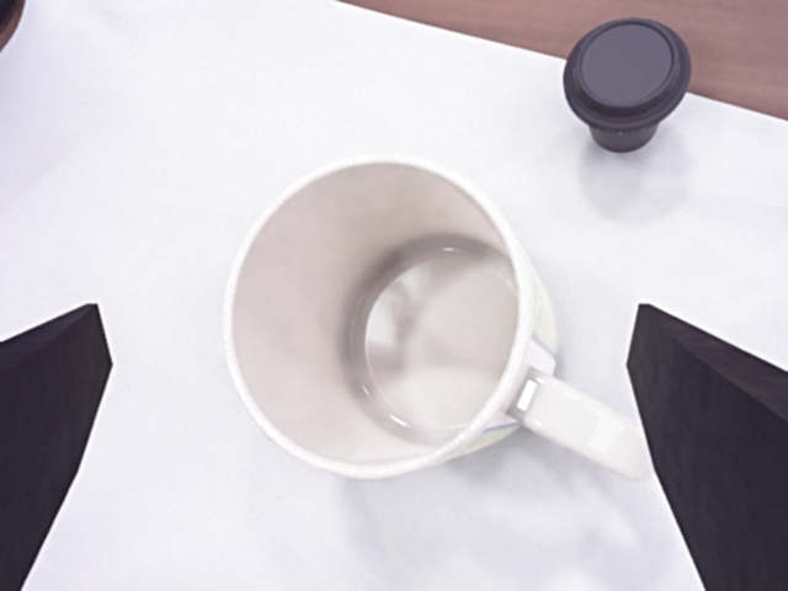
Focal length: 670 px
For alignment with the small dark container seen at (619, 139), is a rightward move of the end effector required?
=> Yes
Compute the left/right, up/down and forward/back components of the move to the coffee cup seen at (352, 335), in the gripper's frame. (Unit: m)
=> In the end effector's own frame, reaching the coffee cup seen at (352, 335) takes a move of 0.012 m to the left, 0.081 m down and 0.127 m forward.
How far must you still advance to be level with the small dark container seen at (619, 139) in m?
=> The remaining forward travel before the fingers are even with the small dark container seen at (619, 139) is 0.142 m.
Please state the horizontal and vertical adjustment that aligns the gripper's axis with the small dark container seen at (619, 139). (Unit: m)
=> The alignment correction needed for the small dark container seen at (619, 139) in the gripper's own frame is 0.078 m to the right and 0.013 m down.
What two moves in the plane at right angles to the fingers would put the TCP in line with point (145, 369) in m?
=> The end effector points straight at point (145, 369) after shifting 0.098 m to the left and 0.111 m down.
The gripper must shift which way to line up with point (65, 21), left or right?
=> The lateral correction needed for point (65, 21) is to the left.
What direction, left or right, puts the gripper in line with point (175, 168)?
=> In the photo, point (175, 168) is found to the left of the gripper.
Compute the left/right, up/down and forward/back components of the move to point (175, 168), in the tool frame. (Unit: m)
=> Measured from the fingertips in the gripper's frame, point (175, 168) lies 0.093 m to the left, 0.046 m down and 0.208 m forward.
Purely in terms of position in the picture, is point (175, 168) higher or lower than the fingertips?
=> Point (175, 168) is higher in the picture.
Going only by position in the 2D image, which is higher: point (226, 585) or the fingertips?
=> In the 2D image, the fingertips appear higher than point (226, 585).
